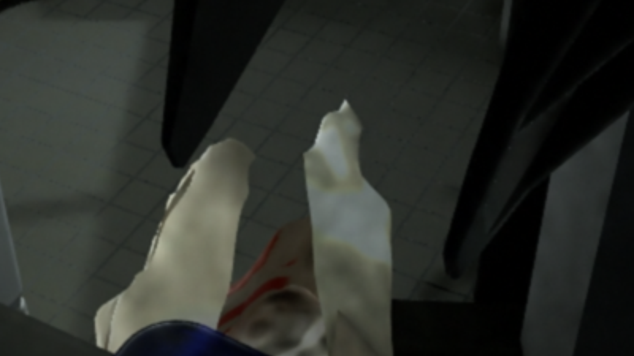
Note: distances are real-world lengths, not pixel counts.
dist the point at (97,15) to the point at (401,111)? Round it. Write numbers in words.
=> forty-seven centimetres
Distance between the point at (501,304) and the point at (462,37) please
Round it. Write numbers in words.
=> fifty-nine centimetres
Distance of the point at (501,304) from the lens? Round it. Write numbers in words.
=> one hundred six centimetres
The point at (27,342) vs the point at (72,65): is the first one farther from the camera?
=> no
